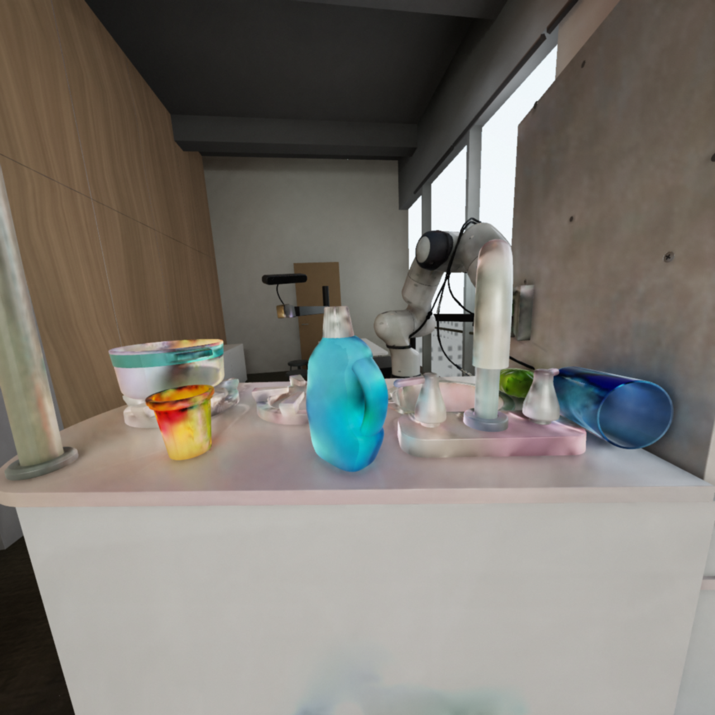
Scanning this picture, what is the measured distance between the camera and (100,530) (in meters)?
0.207

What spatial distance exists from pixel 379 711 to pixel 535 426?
272mm

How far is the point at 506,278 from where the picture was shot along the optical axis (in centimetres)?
15.0

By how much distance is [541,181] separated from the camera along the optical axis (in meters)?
0.349

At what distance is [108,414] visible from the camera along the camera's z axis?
36.0cm

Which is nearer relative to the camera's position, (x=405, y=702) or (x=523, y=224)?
(x=405, y=702)

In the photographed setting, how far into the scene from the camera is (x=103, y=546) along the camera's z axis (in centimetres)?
20.9

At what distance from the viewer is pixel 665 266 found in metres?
0.207

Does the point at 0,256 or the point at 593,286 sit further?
the point at 593,286

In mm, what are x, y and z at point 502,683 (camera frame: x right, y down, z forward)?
(115, 258, 217)

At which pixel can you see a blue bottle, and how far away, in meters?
(351, 427), 0.200 meters

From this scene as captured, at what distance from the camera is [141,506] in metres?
0.202

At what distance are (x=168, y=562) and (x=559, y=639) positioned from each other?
303 mm

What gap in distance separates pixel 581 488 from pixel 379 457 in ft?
0.459

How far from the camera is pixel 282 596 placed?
0.211 metres

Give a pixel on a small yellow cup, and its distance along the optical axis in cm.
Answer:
(188,434), 23.6 cm

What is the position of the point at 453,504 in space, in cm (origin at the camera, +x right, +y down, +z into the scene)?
(6.7, 10.2, 19.1)

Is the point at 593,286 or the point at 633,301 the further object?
the point at 593,286

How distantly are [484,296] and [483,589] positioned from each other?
212 millimetres
